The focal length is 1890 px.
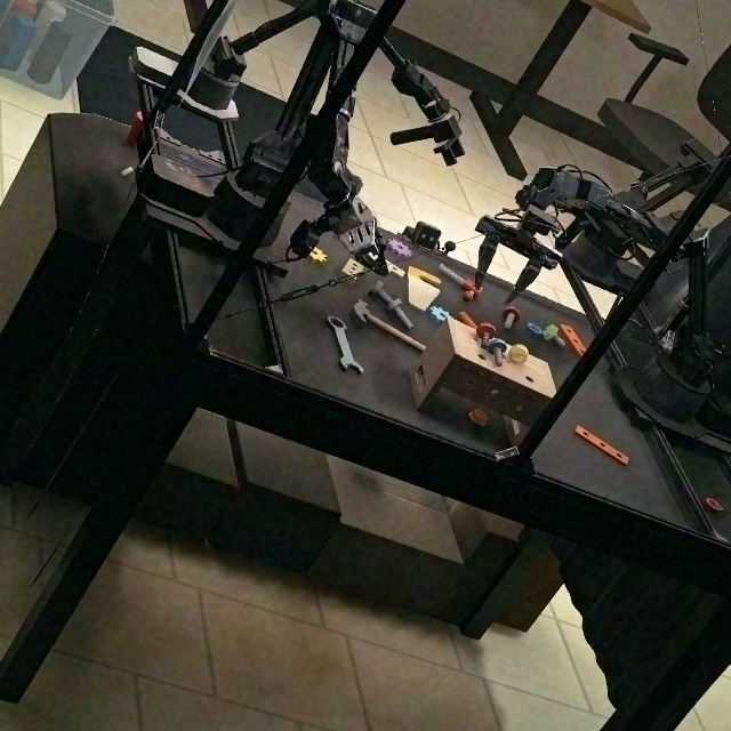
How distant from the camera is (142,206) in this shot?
10.418 feet

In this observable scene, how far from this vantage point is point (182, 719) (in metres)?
3.431

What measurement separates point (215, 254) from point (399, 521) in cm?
106.2

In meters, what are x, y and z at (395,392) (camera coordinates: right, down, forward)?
(0.051, 0.045, 3.158)

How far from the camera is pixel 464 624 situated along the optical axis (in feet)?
13.665

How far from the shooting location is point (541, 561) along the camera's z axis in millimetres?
4197

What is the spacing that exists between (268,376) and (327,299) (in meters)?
0.416

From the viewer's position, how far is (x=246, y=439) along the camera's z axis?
13.080 ft

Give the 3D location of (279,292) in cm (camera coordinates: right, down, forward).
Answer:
(-14.8, -12.4, 323.2)

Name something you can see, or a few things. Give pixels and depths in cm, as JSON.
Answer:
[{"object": "grey wrench", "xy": [344, 352], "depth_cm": 315.6}, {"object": "orange strip", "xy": [625, 459], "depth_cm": 340.9}, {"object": "toy hammer", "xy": [361, 314], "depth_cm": 328.4}, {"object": "toy saw", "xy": [416, 291], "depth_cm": 352.7}]

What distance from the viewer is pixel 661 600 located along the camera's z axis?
3.719m

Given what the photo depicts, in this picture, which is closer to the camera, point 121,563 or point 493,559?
point 121,563

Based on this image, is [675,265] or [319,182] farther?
[675,265]

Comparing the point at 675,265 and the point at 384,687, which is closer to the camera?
the point at 384,687

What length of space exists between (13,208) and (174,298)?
940mm

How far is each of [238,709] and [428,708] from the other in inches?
19.64

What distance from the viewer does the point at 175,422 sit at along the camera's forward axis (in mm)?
2957

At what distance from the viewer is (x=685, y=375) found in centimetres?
359.8
